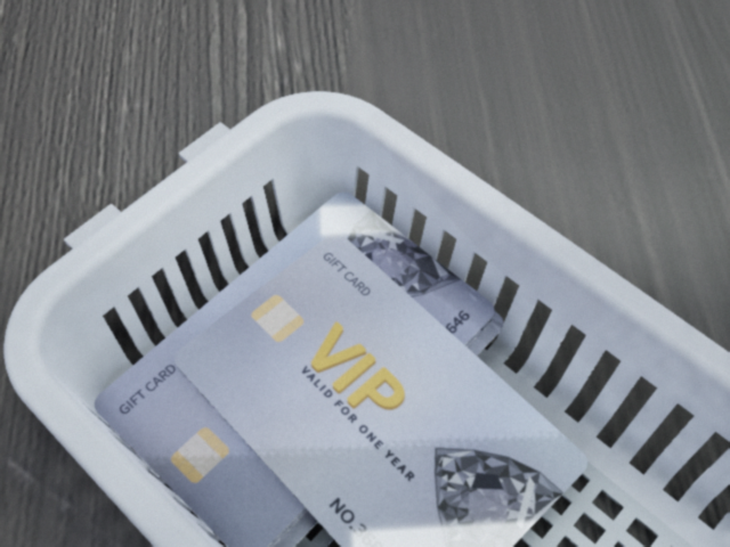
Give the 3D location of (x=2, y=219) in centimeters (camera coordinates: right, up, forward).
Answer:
(-10.3, 1.5, 25.0)

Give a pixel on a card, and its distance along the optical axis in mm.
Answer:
[210,443], 199 mm

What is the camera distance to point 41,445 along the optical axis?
0.708 feet

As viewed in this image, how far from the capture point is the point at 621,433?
219 mm

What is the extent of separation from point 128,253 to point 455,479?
0.294ft

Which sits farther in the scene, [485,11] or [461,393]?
[485,11]

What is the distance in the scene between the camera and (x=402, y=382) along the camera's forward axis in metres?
0.206

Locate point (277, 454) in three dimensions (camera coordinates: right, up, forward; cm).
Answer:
(-2.0, -4.1, 19.6)

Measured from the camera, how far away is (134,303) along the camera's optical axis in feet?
0.776

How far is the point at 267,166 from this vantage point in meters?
0.222

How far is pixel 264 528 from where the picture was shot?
0.189 meters

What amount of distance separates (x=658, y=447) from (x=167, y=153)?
0.161 m

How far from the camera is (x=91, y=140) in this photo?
0.870ft

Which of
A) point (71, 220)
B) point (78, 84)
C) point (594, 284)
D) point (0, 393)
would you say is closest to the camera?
point (594, 284)

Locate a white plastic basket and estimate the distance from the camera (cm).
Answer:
[291,150], 22.5 cm

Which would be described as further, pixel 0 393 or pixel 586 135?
pixel 586 135

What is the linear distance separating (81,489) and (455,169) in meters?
0.118

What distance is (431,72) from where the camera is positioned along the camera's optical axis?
28.2 centimetres

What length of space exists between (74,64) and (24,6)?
3.4 centimetres
